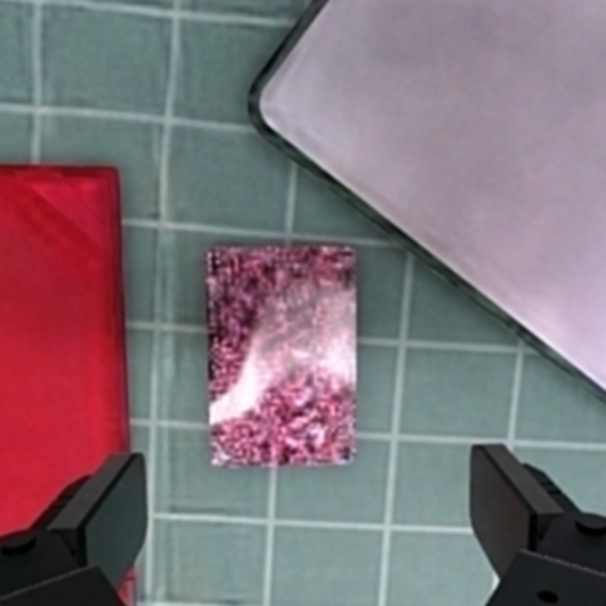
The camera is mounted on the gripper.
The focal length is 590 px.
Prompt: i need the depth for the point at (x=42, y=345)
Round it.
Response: About 9 inches

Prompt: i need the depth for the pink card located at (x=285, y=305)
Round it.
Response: About 9 inches

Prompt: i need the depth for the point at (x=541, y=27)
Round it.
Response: About 8 inches

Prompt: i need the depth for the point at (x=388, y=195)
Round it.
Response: About 9 inches

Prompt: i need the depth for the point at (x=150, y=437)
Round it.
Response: About 9 inches

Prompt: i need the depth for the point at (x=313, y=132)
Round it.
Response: About 9 inches

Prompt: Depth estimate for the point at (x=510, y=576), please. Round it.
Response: About 3 inches

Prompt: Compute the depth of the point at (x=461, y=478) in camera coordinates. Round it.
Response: About 10 inches

